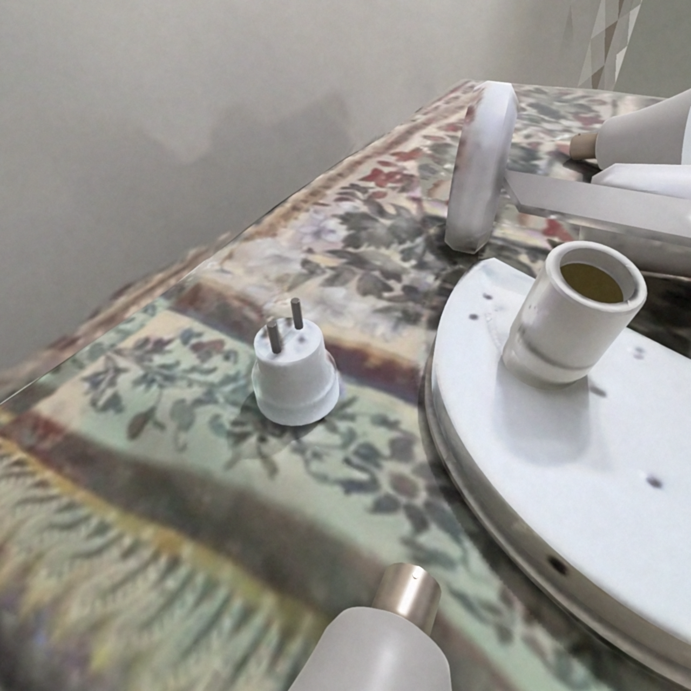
1. Checking: how far is the white spotlight fixture near (651,202) from my camera right now in mm?
239 mm.
2. What's the spatial distance between the white plug adapter near (284,385) and the surface at (654,116) in mm?
347 mm.
3. What's the spatial distance between the white spotlight fixture near (651,202) and the surface at (689,523) in mm?
154 mm.
4. The surface at (654,116) vs the white plug adapter near (284,385), which is nearer the lens?
The white plug adapter near (284,385).
5. Tell me how far into the scene the surface at (567,431) sits, measured from the camera. (in mm)
201 mm.
6. Depth of the surface at (689,523) from the viewer in mm?
171 mm.
7. In the actual world, the surface at (567,431) is how far from the surface at (476,378) in mm?
44 mm.
